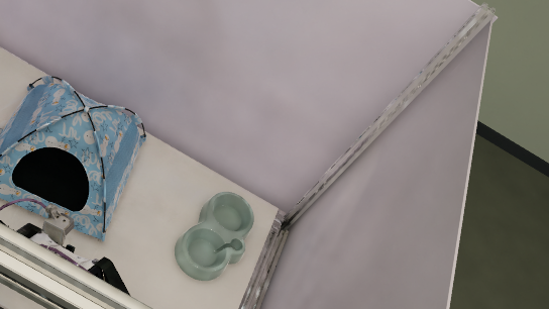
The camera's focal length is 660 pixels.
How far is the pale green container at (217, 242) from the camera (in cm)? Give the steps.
True size ≈ 16.0 cm
Edges: (197, 223), (242, 256)
Size in pixels = √((242 − 197)² + (256 − 223)²) = 56 px
Depth = focal length × true size ÷ size in pixels = 660 × 16.0 ÷ 56 = 188.6 cm
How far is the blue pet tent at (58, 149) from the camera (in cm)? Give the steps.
True size ≈ 36.3 cm
Edges: (5, 127), (128, 179)
Size in pixels = √((128 − 5)² + (179 − 127)²) = 134 px
Depth = focal length × true size ÷ size in pixels = 660 × 36.3 ÷ 134 = 178.8 cm
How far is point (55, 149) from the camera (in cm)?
190.3
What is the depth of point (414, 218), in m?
1.223
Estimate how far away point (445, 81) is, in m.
1.486
